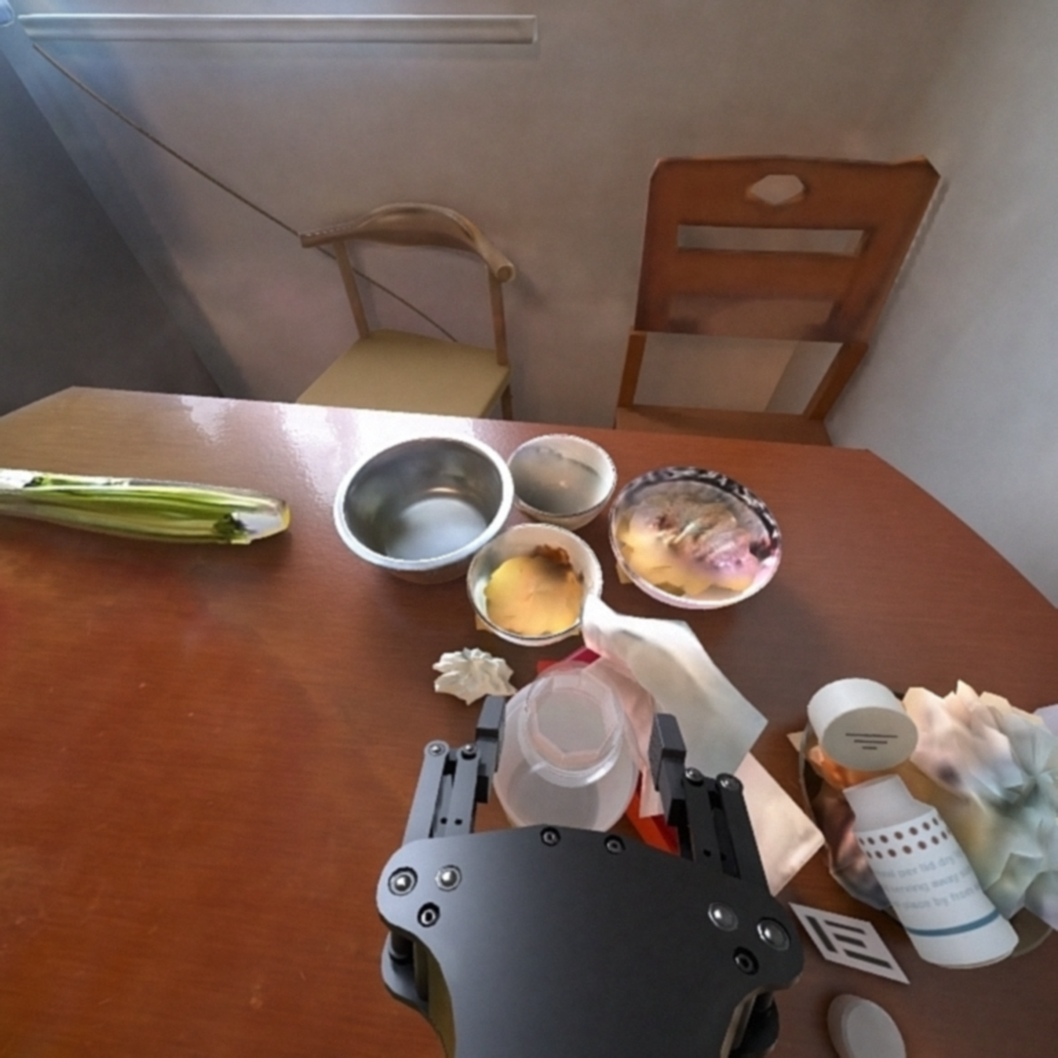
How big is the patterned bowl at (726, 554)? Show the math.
Actual span ≈ 15.0 cm
Edges: (610, 537), (781, 537)
Span in pixels = 781 - 610 = 171 px
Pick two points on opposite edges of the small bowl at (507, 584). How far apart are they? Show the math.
Actual span ≈ 11.3 cm
Edges: (467, 584), (602, 584)
Span in pixels = 602 - 467 = 135 px
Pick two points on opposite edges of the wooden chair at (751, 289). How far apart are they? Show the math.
Actual span ≈ 45.7 cm
Edges: (639, 272), (882, 309)
Span in pixels = √((882 - 639)² + (309 - 272)²) = 246 px
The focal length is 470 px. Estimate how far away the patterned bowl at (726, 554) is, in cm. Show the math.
Depth = focal length × actual span / span in pixels = 470 × 15.0 / 171 = 41.2 cm
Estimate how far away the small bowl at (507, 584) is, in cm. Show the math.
Depth = focal length × actual span / span in pixels = 470 × 11.3 / 135 = 39.3 cm
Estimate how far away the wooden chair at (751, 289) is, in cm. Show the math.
Depth = focal length × actual span / span in pixels = 470 × 45.7 / 246 = 87.3 cm
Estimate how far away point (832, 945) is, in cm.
29.8
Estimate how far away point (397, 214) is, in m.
1.049
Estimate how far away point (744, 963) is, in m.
0.095
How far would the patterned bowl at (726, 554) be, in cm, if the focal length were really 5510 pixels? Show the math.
Depth = focal length × actual span / span in pixels = 5510 × 15.0 / 171 = 483.3 cm
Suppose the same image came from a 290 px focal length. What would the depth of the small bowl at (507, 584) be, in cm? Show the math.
Depth = focal length × actual span / span in pixels = 290 × 11.3 / 135 = 24.3 cm
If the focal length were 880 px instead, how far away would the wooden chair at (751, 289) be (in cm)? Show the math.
Depth = focal length × actual span / span in pixels = 880 × 45.7 / 246 = 163.5 cm
